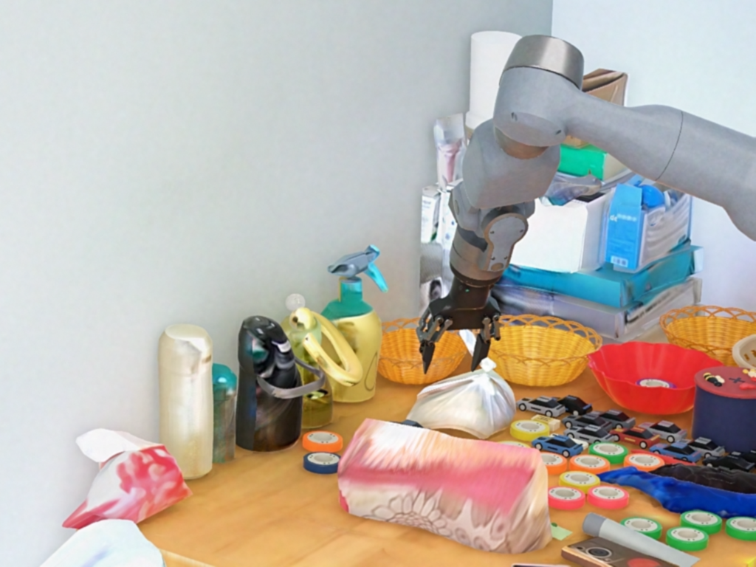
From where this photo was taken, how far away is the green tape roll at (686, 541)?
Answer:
The camera is 3.74 metres from the green tape roll at (686, 541).
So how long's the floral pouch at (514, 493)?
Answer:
close to 0.27 metres
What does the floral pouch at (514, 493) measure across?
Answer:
Around 0.12 metres, I'd say.
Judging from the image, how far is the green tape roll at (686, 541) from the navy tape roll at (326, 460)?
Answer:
The distance is about 0.50 metres.
